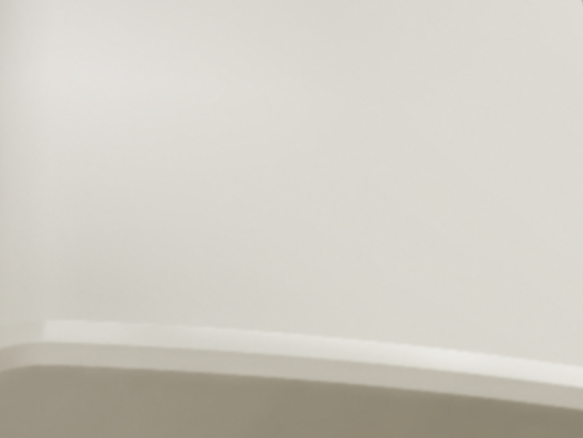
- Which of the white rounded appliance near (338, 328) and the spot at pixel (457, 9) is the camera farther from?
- The spot at pixel (457, 9)
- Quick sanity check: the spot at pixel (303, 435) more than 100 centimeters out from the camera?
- No
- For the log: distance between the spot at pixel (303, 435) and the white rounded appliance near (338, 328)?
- 4 centimeters
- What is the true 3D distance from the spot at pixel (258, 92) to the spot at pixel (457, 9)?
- 10 centimeters
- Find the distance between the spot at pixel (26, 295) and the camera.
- 42 centimeters
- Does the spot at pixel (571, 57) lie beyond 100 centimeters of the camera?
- No
